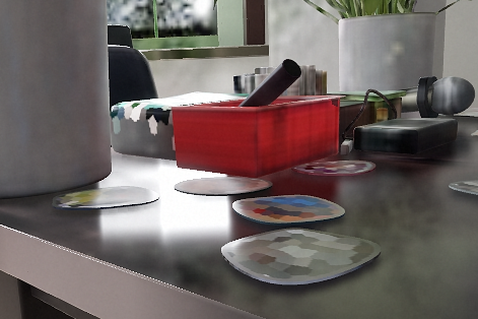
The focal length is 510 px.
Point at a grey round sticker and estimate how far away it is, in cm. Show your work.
Position in the image: (324, 251)
Opposite edges: (222, 256), (378, 256)
Size in pixels = 378 - 222 = 156 px
True size ≈ 6.6 cm
Distance = focal length * true size / size in pixels = 510 * 6.6 / 156 = 21.6 cm
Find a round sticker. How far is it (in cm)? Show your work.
Position in the image: (236, 184)
Opposite edges: (173, 186), (271, 186)
Size in pixels = 271 - 173 = 98 px
True size ≈ 6.9 cm
Distance = focal length * true size / size in pixels = 510 * 6.9 / 98 = 35.9 cm
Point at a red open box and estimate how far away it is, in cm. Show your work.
Position in the image: (294, 121)
Opposite edges: (257, 106), (260, 176)
Size in pixels = sqrt((260 - 257)^2 + (176 - 106)^2) = 70 px
True size ≈ 5.4 cm
Distance = focal length * true size / size in pixels = 510 * 5.4 / 70 = 39.3 cm
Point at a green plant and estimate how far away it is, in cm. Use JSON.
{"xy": [18, 101], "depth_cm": 34.6}
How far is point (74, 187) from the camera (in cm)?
38.0
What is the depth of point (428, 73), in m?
0.85
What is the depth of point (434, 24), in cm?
84.4
